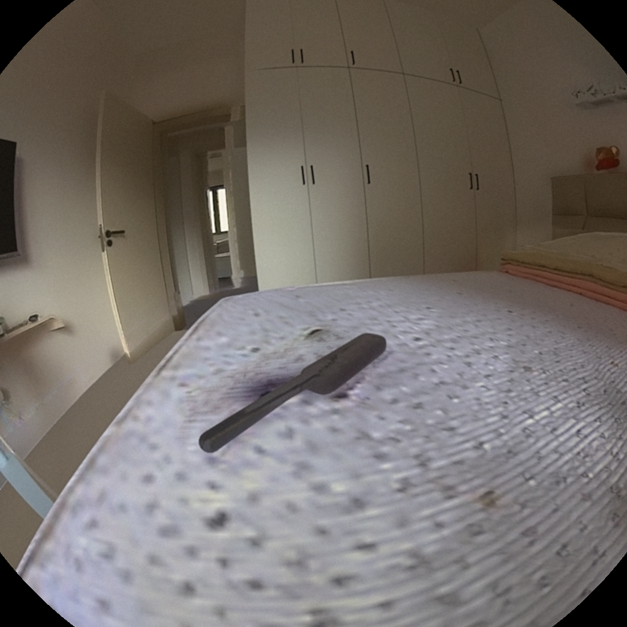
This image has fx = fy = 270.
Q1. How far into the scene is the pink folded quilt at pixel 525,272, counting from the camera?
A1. 101.9cm

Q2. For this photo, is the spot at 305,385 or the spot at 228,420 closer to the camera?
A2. the spot at 228,420

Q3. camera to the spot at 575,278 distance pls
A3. 72.4cm

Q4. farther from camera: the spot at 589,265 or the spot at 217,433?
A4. the spot at 589,265

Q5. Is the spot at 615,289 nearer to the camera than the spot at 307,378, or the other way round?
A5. the spot at 307,378

